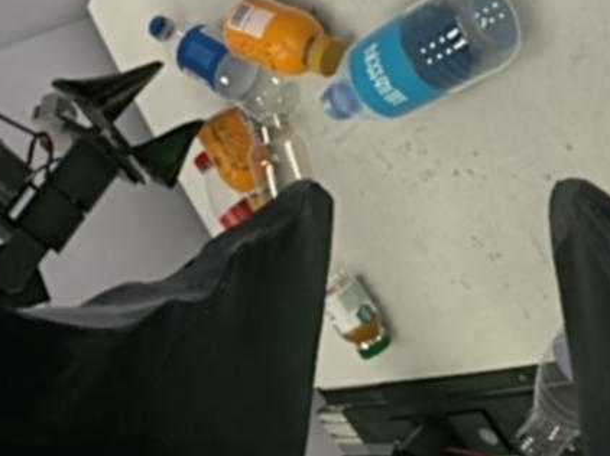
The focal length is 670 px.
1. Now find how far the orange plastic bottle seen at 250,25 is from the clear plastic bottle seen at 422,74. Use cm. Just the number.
21.2
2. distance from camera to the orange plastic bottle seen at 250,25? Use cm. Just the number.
60.7
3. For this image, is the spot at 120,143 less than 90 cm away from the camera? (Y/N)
Y.
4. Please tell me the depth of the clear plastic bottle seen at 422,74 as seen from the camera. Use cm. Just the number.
46.7
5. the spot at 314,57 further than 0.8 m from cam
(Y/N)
N.
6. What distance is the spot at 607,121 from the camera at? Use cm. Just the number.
45.2
